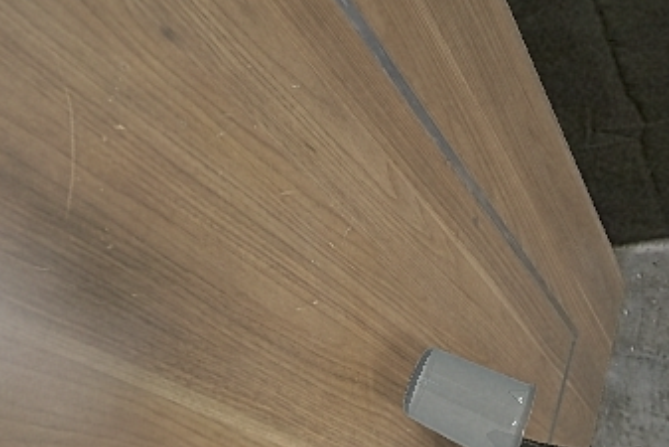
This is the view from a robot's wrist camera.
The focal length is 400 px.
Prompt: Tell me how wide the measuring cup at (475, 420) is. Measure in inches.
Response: Approximately 2.6 in.

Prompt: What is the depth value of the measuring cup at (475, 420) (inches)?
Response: Roughly 12.7 in.

